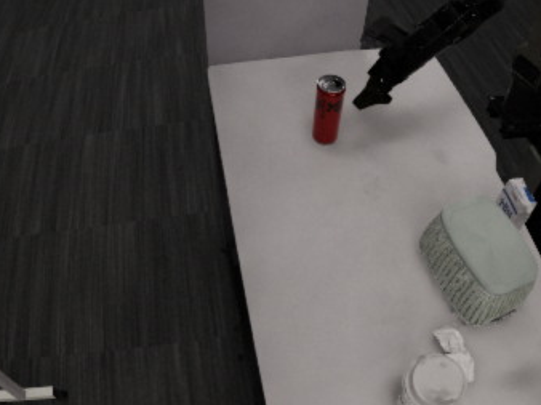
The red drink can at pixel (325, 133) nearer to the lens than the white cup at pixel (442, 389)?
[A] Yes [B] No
[B] No

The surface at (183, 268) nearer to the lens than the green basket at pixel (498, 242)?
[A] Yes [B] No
[B] No

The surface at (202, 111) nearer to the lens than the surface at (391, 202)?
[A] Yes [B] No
[B] No

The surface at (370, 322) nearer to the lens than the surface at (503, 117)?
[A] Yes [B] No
[A] Yes

